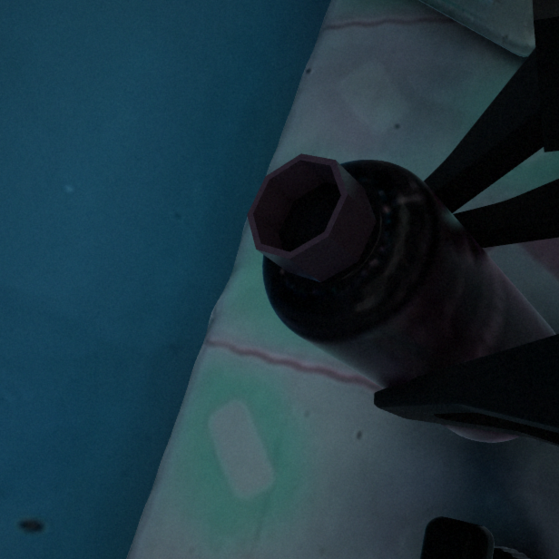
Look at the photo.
How far into the scene is the spot at (x=194, y=387), counting from the camera? In meters, please.
0.331
How far into the scene is the spot at (x=328, y=269), counting from the camera? In meters, please.
0.164
How far into the scene is the spot at (x=44, y=24), counting from the camera? In meters, please.
0.298
How far into the scene is the spot at (x=447, y=240), counting from the camera? In meters, please.
0.169
How far into the scene is the spot at (x=126, y=147), counting from the camera? In meters, please.
0.335
How far into the scene is the spot at (x=124, y=459), counting from the camera? In meters, please.
0.354
Let me check the distance from the spot at (x=328, y=269) to the spot at (x=124, y=459). In meters, please.
0.221
Tell me the distance from the camera to the spot at (x=232, y=163). In meters, please.
0.390
